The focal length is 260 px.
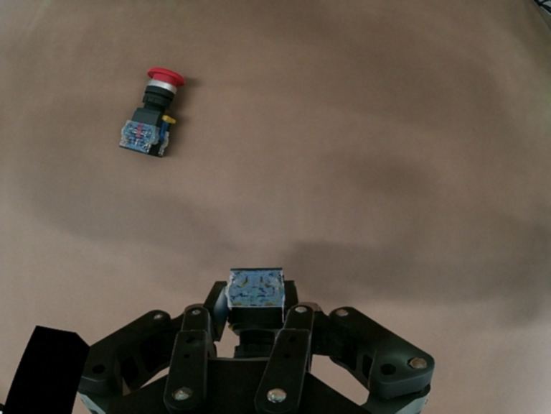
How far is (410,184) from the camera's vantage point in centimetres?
22.7

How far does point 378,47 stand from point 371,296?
0.259 metres

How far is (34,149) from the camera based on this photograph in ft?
0.733

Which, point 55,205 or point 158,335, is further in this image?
point 55,205

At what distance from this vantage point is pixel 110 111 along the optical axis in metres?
0.224

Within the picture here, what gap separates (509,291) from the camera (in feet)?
0.754

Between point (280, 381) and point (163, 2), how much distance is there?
0.366 m

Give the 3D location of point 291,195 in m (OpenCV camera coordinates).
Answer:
(0.014, -0.010, 0.226)

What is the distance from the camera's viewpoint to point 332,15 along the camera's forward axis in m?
0.224

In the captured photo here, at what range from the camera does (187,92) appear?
224 mm

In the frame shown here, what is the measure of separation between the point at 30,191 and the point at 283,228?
326 mm

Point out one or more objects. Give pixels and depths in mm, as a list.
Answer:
- button (138, 131): 195 mm

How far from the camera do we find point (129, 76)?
0.733ft

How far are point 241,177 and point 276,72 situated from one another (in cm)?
10.8

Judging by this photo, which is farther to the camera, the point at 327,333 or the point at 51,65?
the point at 51,65

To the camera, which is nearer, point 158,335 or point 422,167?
point 158,335

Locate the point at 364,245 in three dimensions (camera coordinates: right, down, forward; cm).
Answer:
(8.3, 3.6, 22.7)

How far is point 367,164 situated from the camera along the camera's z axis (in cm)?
22.6
